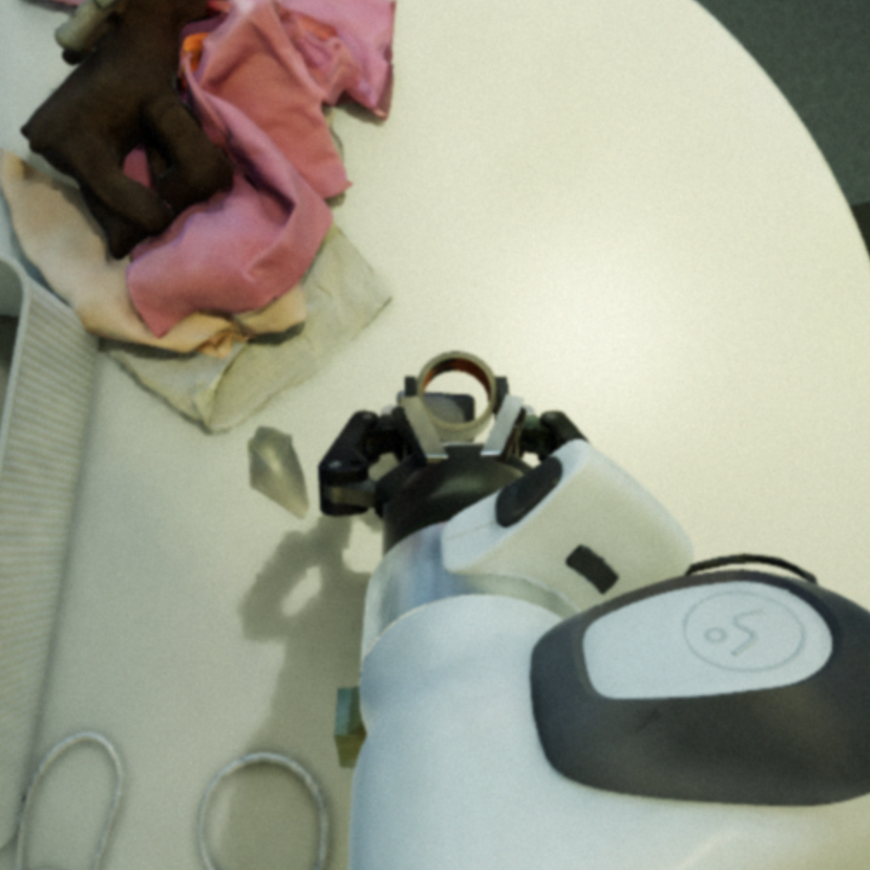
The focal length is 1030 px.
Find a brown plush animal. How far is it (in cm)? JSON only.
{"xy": [108, 94], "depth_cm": 71.5}
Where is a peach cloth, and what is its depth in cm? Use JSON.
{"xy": [83, 279], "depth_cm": 73.2}
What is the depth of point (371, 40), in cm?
78.8
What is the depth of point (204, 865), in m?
0.688
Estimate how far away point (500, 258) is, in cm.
77.2
